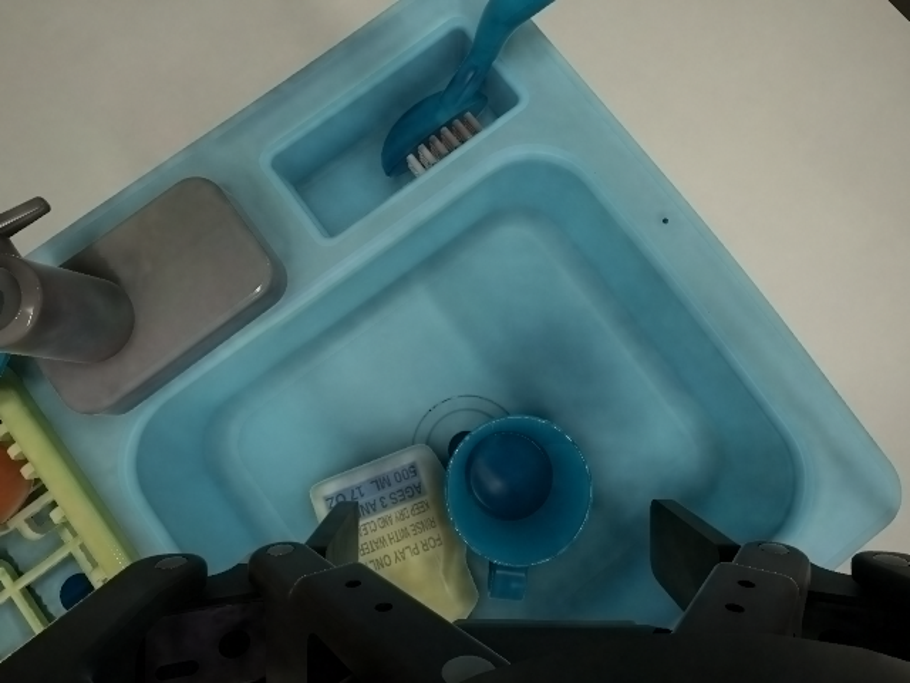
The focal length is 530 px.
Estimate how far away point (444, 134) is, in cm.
20.9
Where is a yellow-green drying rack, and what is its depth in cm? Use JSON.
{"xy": [41, 444], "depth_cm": 17.9}
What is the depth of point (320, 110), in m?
0.198
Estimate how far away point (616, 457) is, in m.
0.247
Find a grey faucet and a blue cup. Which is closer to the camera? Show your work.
Grey faucet: pixel (100, 309), depth ≈ 15.9 cm
Blue cup: pixel (504, 512), depth ≈ 24.3 cm
Comparison: 15.9 < 24.3
Closer to the camera: grey faucet
